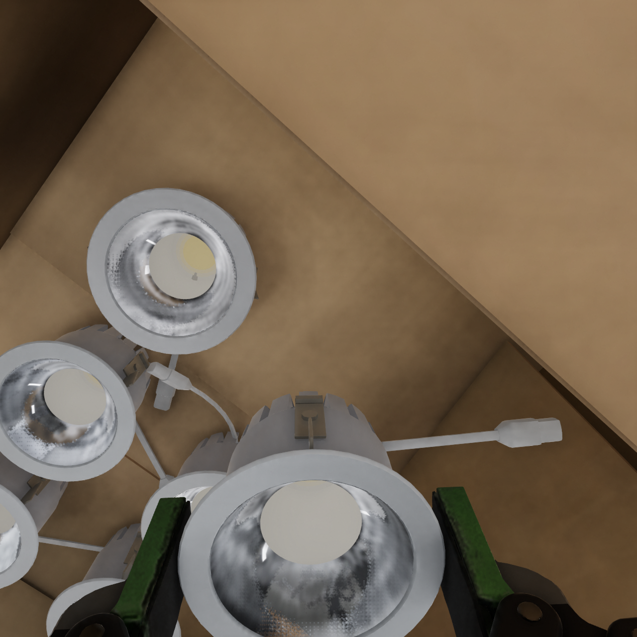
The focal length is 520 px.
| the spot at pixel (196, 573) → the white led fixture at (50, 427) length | 144 mm |
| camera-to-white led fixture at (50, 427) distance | 237 mm |
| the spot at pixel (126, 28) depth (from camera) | 206 mm |
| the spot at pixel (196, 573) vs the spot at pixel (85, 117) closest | The spot at pixel (196, 573) |
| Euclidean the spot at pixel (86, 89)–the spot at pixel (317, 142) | 154 mm |
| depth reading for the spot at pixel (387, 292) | 256 mm |
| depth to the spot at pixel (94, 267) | 201 mm |
